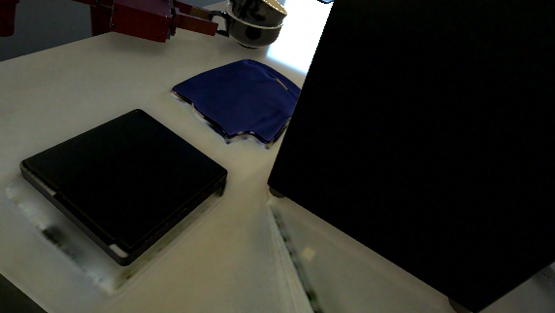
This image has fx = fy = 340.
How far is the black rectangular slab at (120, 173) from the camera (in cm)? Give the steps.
Actual size ~ 13.3 cm
Endpoints: (75, 224), (164, 126)
Apparent size = sqrt((164 - 75)**2 + (224 - 126)**2) = 132 px
Distance from the camera = focal length * actual size / apparent size = 340 * 13.3 / 132 = 34.3 cm
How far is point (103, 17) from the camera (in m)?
0.963
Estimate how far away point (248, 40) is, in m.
0.578
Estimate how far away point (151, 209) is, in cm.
30.2
